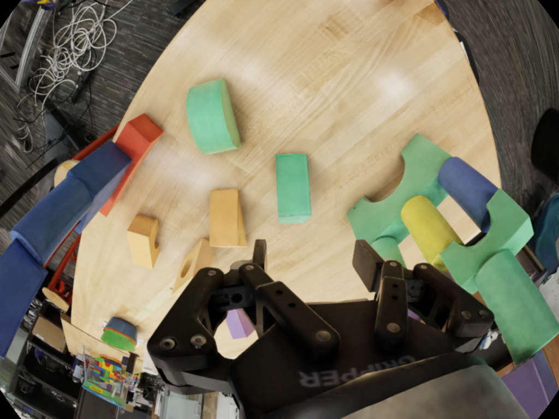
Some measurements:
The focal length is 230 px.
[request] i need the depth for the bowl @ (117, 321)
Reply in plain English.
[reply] The depth is 20.2 in.
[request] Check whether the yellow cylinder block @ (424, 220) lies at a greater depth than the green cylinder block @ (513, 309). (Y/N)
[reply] Y
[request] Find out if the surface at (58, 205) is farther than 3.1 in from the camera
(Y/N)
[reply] Y
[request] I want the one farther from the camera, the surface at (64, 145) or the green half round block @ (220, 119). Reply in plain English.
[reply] That would be the surface at (64, 145).
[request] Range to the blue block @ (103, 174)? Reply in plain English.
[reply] Somewhere near 6.8 in.
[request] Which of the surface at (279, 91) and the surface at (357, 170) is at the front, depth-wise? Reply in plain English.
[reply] The surface at (279, 91), I think.
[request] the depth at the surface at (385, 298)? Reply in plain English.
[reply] Depth: 3.1 in.
